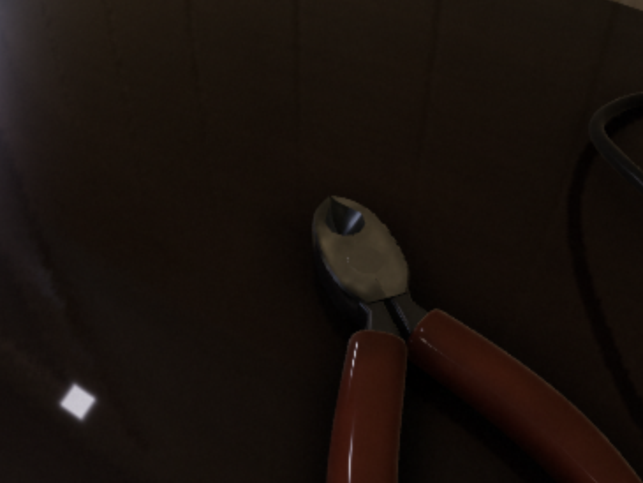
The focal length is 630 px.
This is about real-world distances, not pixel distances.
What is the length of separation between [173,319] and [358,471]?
48mm

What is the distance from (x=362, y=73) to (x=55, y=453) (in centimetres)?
12.9

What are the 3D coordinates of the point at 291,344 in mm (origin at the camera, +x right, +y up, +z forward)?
(-5, -19, 114)

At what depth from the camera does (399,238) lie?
13.2 cm

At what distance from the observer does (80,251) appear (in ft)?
0.42

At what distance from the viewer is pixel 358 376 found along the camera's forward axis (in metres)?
0.10

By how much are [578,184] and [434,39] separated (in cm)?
7.3

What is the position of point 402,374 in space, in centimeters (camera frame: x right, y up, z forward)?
(1.3, -2.2, 10.1)

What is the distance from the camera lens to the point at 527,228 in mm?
134

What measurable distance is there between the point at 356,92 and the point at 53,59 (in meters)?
0.10

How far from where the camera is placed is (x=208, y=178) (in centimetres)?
14.5

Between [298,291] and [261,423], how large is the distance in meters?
0.03

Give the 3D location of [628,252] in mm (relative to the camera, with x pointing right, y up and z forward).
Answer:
(68, -3, 129)

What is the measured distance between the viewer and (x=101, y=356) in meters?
0.11

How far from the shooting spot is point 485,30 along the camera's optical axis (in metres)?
0.20

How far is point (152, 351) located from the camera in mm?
112

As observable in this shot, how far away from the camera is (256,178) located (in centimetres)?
14.5
